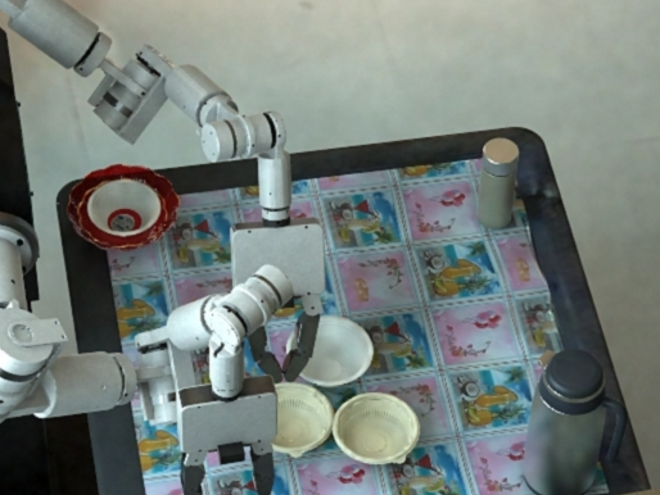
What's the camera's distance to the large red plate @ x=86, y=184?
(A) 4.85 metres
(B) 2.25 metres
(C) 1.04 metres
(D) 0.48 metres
A
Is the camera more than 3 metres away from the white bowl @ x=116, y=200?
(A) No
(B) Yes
B
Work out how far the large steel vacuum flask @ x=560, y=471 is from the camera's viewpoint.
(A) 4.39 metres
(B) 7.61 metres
A
